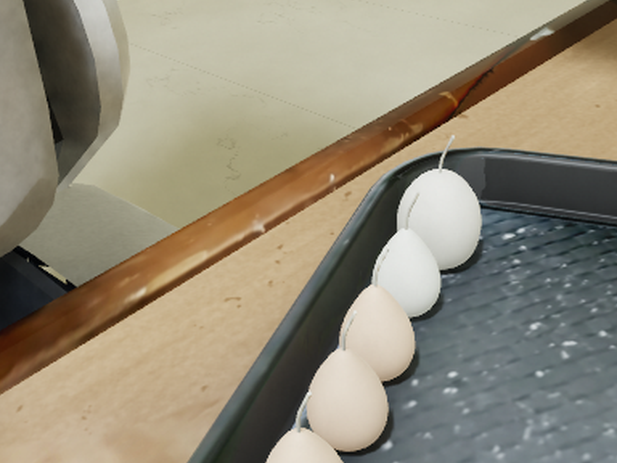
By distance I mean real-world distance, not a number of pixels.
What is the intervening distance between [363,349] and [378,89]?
1568mm

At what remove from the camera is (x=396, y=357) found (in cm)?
25.1

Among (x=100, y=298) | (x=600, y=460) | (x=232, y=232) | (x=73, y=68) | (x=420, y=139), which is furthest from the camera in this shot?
(x=420, y=139)

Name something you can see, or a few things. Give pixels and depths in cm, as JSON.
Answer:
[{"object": "peach candle", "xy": [359, 396], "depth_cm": 22.5}]

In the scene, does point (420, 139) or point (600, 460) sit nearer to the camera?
point (600, 460)

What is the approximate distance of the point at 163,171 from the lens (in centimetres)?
153.1

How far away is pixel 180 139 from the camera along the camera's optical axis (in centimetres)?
164.3

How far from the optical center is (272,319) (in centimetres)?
30.0

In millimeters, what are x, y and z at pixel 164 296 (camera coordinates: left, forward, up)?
(59, 316, -27)

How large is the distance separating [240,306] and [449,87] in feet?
0.648

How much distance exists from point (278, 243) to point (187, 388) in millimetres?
91

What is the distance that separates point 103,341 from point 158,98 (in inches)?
62.88

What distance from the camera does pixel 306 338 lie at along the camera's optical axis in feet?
0.857

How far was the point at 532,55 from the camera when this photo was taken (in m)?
0.473

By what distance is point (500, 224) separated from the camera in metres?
0.336

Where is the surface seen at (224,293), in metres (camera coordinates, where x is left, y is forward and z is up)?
(0.034, 0.315, -0.025)

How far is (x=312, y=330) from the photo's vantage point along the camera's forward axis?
0.871 ft
